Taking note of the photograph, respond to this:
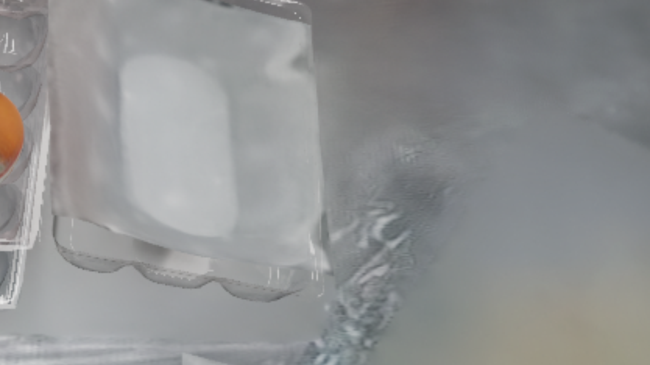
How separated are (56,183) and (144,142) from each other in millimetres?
91

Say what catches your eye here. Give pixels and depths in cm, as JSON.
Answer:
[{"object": "translucent rectangular sheet", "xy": [226, 166], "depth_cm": 87.0}]

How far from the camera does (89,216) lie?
77.3cm

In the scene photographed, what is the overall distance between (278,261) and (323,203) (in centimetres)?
4.9

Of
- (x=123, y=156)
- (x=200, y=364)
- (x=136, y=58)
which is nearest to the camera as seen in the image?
(x=200, y=364)

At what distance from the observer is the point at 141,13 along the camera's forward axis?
907mm

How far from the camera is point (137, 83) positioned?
880 millimetres

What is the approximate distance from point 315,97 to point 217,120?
0.06 m

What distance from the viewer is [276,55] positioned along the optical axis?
0.93 metres

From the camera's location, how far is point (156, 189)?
2.727 ft

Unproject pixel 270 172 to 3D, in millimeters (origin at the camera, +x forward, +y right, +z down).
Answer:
(871, -31, -6)

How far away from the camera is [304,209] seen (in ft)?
2.77

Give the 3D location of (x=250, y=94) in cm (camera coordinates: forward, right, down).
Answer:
(91.3, -4.5, -5.3)

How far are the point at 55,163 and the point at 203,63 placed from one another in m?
0.16

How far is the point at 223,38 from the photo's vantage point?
92.6 cm

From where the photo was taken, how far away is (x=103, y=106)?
840 millimetres

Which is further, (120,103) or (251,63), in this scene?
(251,63)

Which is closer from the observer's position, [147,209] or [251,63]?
[147,209]
